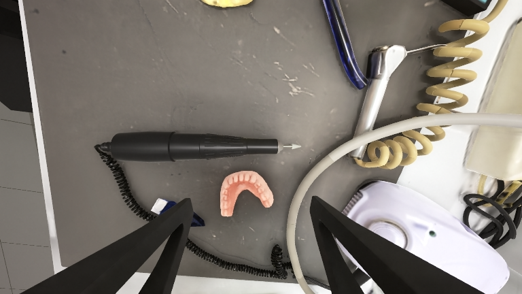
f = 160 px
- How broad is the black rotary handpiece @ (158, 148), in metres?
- 0.025 m
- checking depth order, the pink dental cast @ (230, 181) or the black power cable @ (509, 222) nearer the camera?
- The pink dental cast
